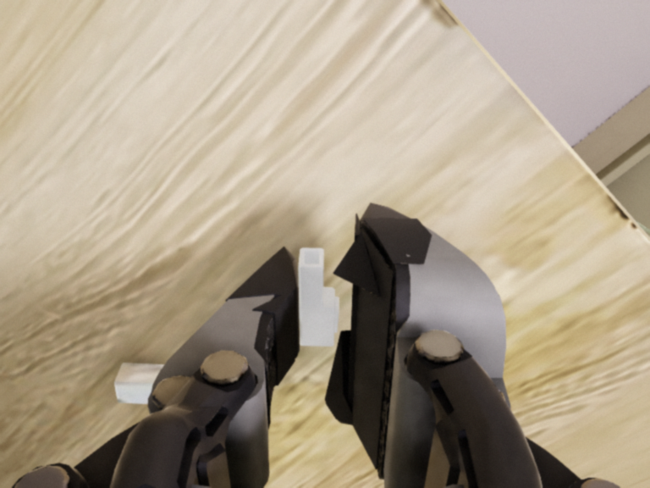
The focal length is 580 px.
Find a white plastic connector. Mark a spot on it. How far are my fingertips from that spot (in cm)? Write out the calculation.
Where the fingertips would meet: at (317, 277), depth ~ 15.4 cm
White plastic connector: at (317, 324), depth ~ 15.1 cm
Forward = object depth - fingertip depth = 15.1 - 15.4 = -0.3 cm
Right of the fingertips ~ 0.0 cm
Down from the fingertips ~ 1.2 cm
Distance = sqrt(forward**2 + right**2 + down**2) = sqrt((-0.3)**2 + 0.0**2 + 1.2**2) = 1.2 cm
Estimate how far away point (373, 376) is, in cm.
12.6
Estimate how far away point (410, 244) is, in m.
0.11
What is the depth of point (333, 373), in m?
0.15
